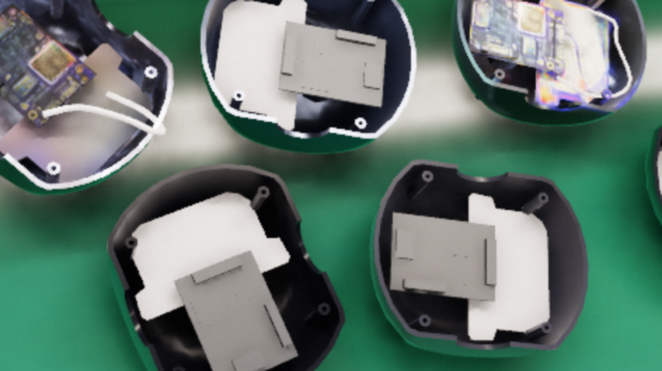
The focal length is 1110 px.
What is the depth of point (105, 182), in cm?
55.2
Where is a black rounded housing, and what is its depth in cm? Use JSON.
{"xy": [215, 255], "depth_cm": 52.7}
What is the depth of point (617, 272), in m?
0.608
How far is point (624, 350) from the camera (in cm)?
59.1
